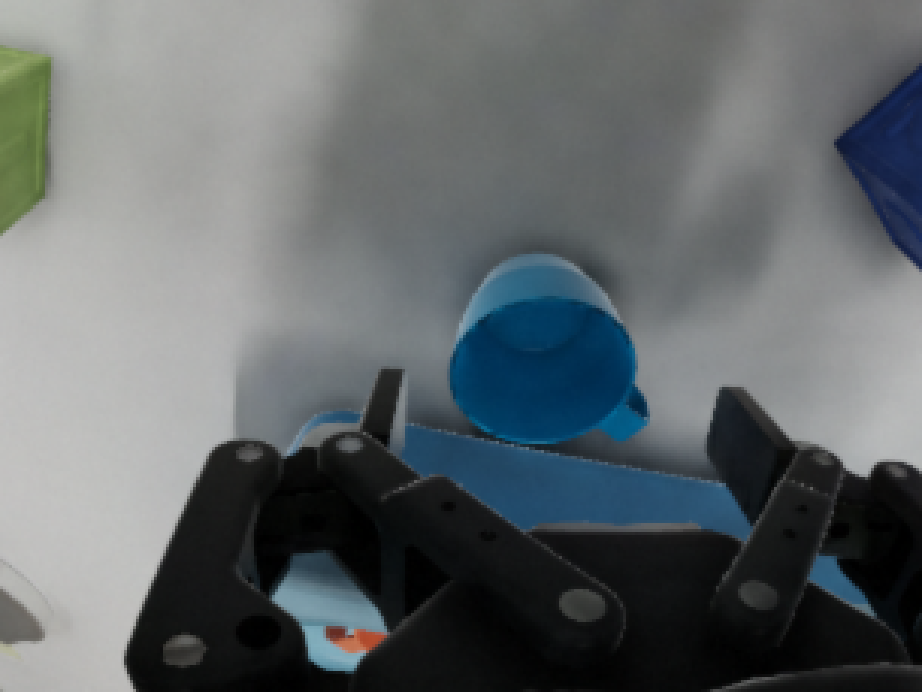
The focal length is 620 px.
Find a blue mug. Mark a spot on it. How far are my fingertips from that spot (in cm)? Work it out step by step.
Where the fingertips would meet: pixel (559, 388), depth ≈ 17.3 cm
Blue mug: pixel (569, 376), depth ≈ 21.0 cm
Forward = object depth − fingertip depth = 21.0 − 17.3 = 3.7 cm
Right of the fingertips ≈ 0.9 cm
Down from the fingertips ≈ -0.1 cm
Straight-line distance = √(forward² + right² + down²) = √(3.7² + 0.9² + (-0.1)²) = 3.8 cm
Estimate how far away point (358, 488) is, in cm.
10.2
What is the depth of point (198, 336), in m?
0.222
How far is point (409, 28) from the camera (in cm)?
15.8
